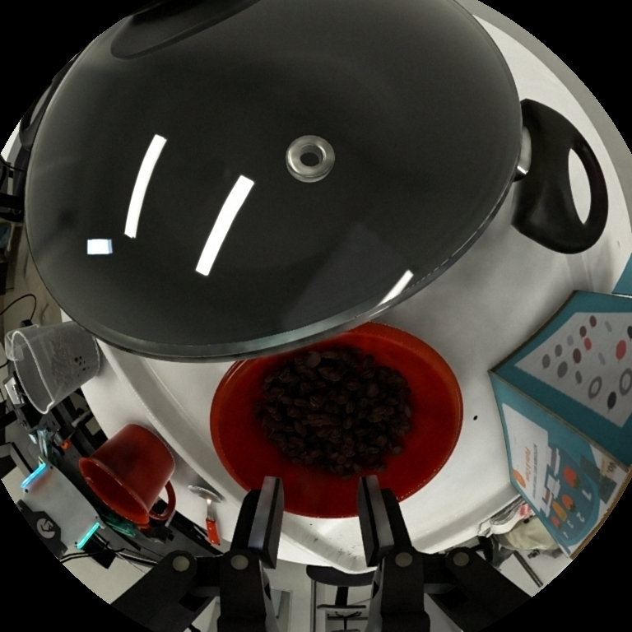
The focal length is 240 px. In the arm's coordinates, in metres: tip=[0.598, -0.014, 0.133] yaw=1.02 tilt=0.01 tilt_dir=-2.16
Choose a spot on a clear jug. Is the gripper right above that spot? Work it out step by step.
Clear jug: pixel (44, 362)
Spot straight below the gripper: (320, 405)
Error right in the image: about -0.231 m
Error up in the image: about 0.033 m
Image right, in the arm's axes = (cos(yaw), sin(yaw)) = (cos(1.02), sin(1.02)) = (0.523, 0.852)
Image up, in the arm's axes = (-sin(yaw), cos(yaw)) = (-0.852, 0.523)
Move = error right * image right + error up * image up = -0.231 * (0.523, 0.852) + 0.033 * (-0.852, 0.523) = (-0.149, -0.180) m
Goal = tip + move = (0.598, -0.014) + (-0.149, -0.180) = (0.449, -0.194) m
Length of the move = sqrt((-0.149)^2 + (-0.180)^2) = 0.234 m
Lined up (within 0.02 m)? 0.234 >= 0.02, so no
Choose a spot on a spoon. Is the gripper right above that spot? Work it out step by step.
Spoon: pixel (211, 497)
Spot straight below the gripper: (320, 405)
Error right in the image: about -0.130 m
Error up in the image: about -0.165 m
Image right, in the arm's axes = (cos(yaw), sin(yaw)) = (cos(1.02), sin(1.02)) = (0.523, 0.852)
Image up, in the arm's axes = (-sin(yaw), cos(yaw)) = (-0.852, 0.523)
Move = error right * image right + error up * image up = -0.130 * (0.523, 0.852) + (-0.165) * (-0.852, 0.523) = (0.073, -0.197) m
Goal = tip + move = (0.598, -0.014) + (0.073, -0.197) = (0.671, -0.211) m
Length of the move = sqrt(0.073^2 + (-0.197)^2) = 0.210 m
Lined up (within 0.02 m)? 0.210 >= 0.02, so no
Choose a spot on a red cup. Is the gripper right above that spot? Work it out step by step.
Red cup: pixel (123, 480)
Spot straight below the gripper: (320, 405)
Error right in the image: about -0.173 m
Error up in the image: about -0.074 m
Image right, in the arm's axes = (cos(yaw), sin(yaw)) = (cos(1.02), sin(1.02)) = (0.523, 0.852)
Image up, in the arm's axes = (-sin(yaw), cos(yaw)) = (-0.852, 0.523)
Move = error right * image right + error up * image up = -0.173 * (0.523, 0.852) + (-0.074) * (-0.852, 0.523) = (-0.027, -0.186) m
Goal = tip + move = (0.598, -0.014) + (-0.027, -0.186) = (0.571, -0.200) m
Length of the move = sqrt((-0.027)^2 + (-0.186)^2) = 0.188 m
Lined up (within 0.02 m)? 0.188 >= 0.02, so no
